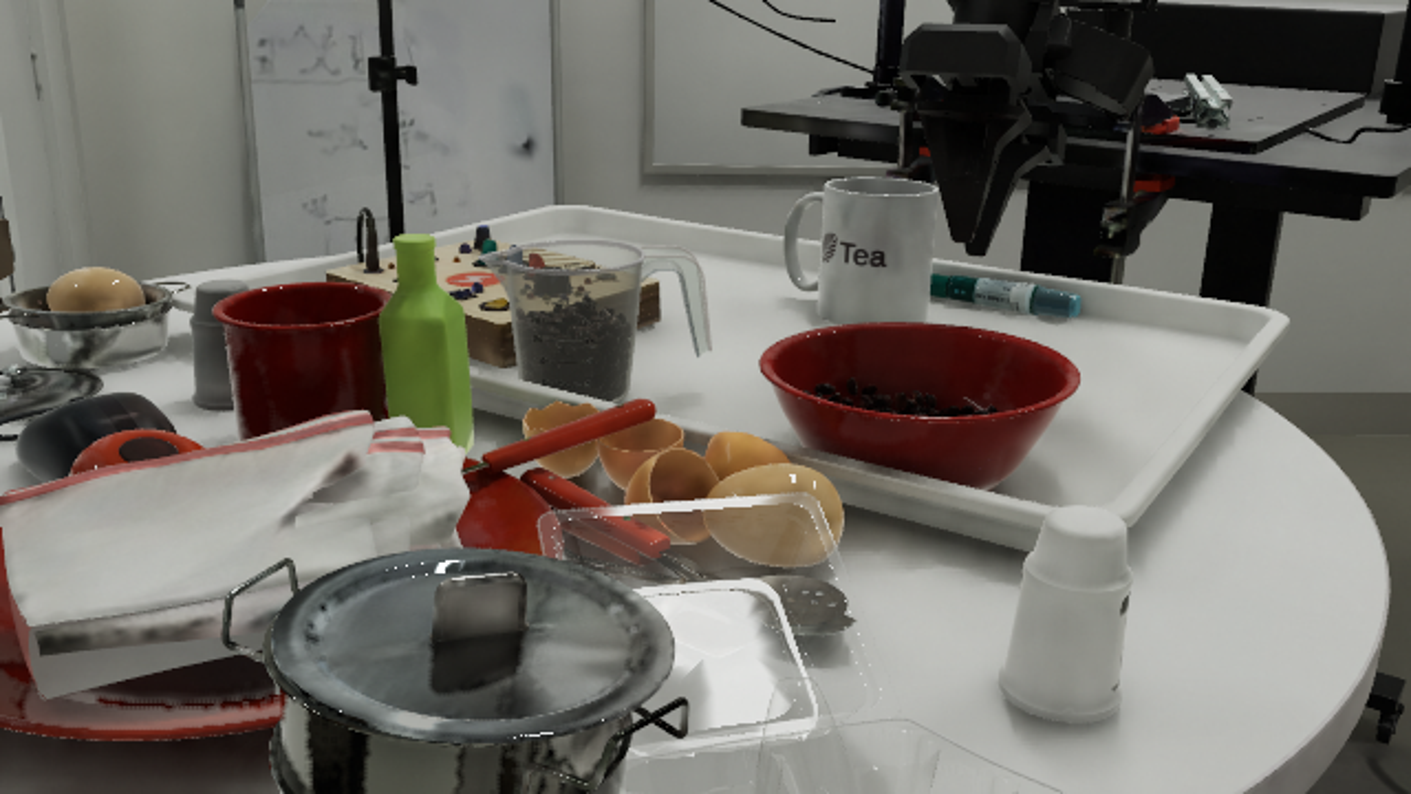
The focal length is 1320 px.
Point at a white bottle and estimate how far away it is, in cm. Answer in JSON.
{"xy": [1052, 607], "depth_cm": 47.2}
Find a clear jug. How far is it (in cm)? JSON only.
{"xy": [576, 307], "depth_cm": 74.3}
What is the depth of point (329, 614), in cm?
34.8
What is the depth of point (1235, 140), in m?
1.062
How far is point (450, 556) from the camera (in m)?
0.386
